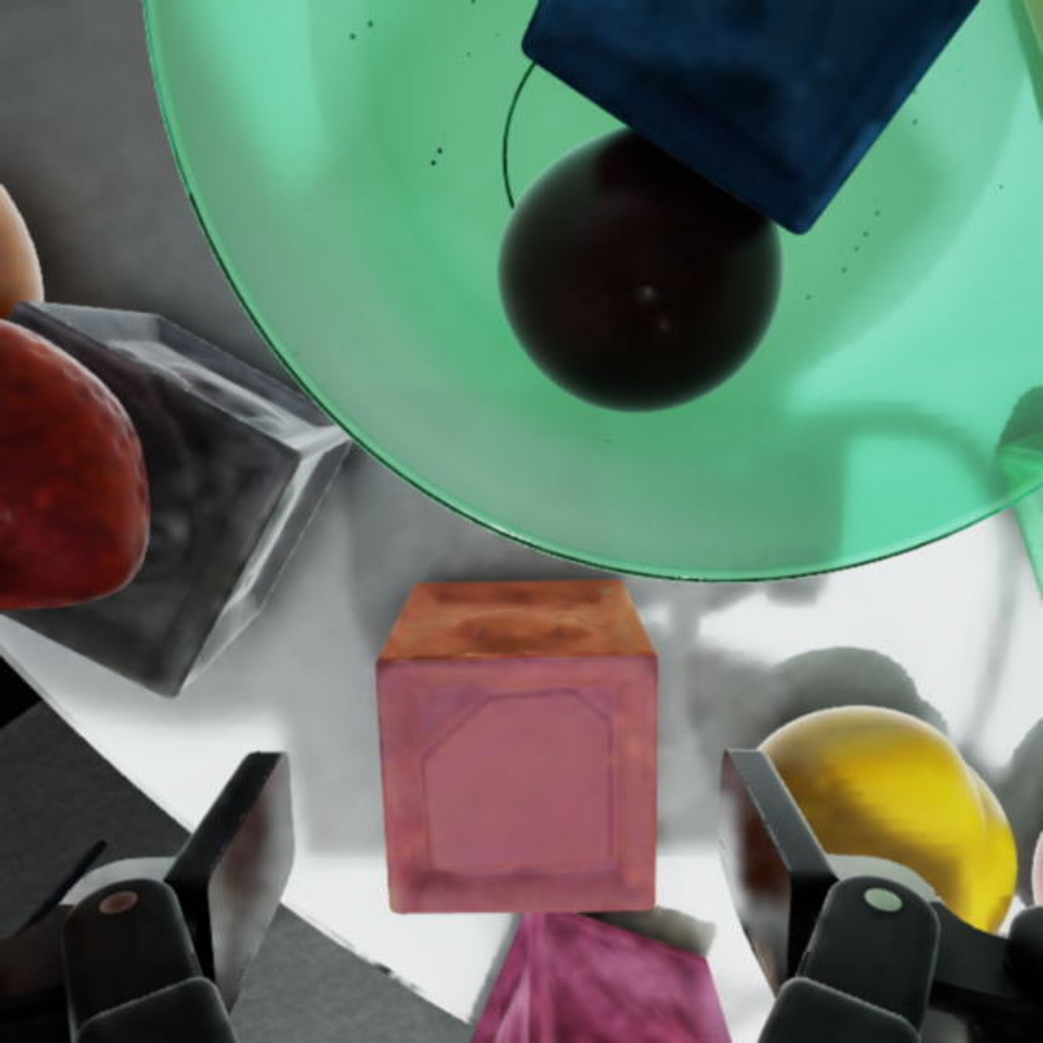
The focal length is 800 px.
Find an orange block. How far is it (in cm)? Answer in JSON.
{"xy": [553, 699], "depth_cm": 15.4}
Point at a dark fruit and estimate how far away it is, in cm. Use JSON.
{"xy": [611, 238], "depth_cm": 13.4}
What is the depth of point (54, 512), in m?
0.108
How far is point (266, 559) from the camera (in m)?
0.191
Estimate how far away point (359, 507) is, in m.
0.198
